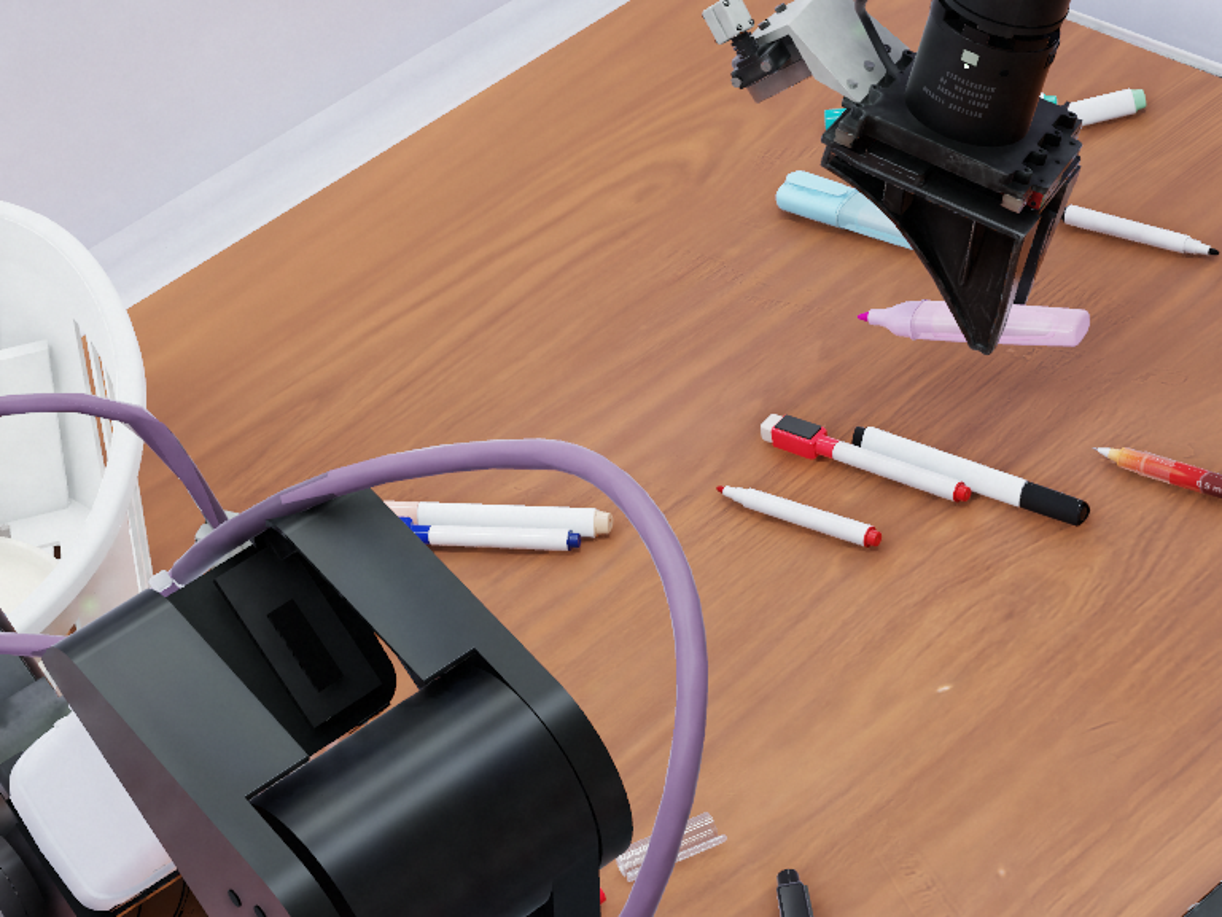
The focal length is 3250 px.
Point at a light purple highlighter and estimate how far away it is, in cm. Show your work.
Location: (1036, 333)
Edges: (1007, 324), (1088, 329)
Size in pixels = √((1088 - 1007)² + (329 - 324)²) = 81 px
Actual size ≈ 3.6 cm
Distance = focal length × actual size / size in pixels = 3250 × 3.6 / 81 = 144.4 cm
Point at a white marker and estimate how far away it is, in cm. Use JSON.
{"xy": [1152, 236], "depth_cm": 160.9}
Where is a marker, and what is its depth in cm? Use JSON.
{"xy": [1124, 101], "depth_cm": 170.2}
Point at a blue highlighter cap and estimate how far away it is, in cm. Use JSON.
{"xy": [820, 198], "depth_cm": 166.5}
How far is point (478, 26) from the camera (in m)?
1.874
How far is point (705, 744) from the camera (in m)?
1.384
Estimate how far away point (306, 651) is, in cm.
83.6
